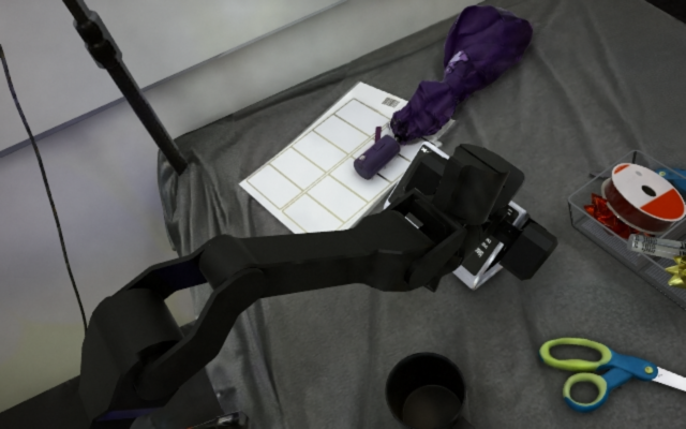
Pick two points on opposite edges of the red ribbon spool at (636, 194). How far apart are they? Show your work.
True size: about 8.9 cm
Edges: (612, 176), (674, 222)
Size in the image = sqrt((674 - 612)^2 + (222 - 176)^2) = 77 px
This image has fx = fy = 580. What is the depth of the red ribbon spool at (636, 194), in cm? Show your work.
Depth = focal length * true size / size in the image = 580 * 8.9 / 77 = 67.0 cm
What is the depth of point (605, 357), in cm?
66.0
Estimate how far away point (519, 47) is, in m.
1.020
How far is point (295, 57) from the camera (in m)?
1.099
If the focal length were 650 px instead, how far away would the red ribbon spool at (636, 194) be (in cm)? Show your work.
Depth = focal length * true size / size in the image = 650 * 8.9 / 77 = 75.1 cm
